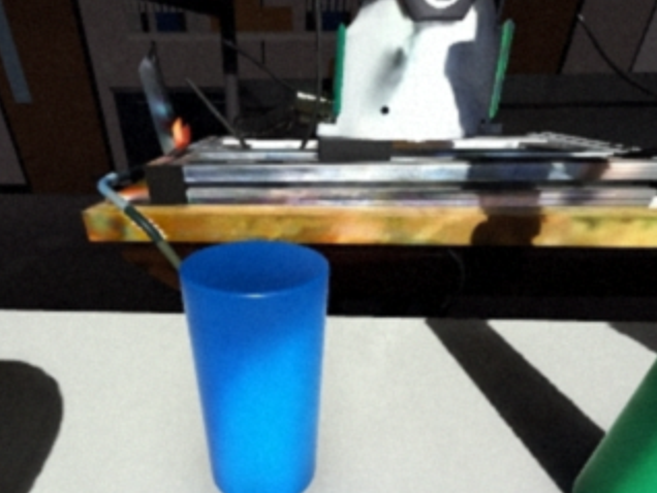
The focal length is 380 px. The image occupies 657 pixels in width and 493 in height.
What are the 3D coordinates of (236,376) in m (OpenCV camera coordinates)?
(-0.018, 0.026, 0.068)

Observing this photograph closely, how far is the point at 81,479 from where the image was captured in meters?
0.09

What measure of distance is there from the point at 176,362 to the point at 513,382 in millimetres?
129

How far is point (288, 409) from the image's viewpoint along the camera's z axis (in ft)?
0.24

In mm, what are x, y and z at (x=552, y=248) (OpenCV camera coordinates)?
(212, 17, 412)

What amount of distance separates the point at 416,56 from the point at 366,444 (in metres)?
0.35

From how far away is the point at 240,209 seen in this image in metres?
0.38

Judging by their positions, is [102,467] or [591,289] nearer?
[102,467]

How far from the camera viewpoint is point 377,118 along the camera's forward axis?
40.1 cm

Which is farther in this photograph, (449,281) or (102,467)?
(449,281)

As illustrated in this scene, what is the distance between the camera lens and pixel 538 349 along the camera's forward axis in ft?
0.54

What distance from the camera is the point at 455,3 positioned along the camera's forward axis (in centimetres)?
37.6

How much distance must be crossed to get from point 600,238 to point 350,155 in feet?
0.79

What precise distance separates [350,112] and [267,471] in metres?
0.38

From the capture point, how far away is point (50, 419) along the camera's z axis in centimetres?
10.5

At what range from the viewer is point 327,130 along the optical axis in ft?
1.44
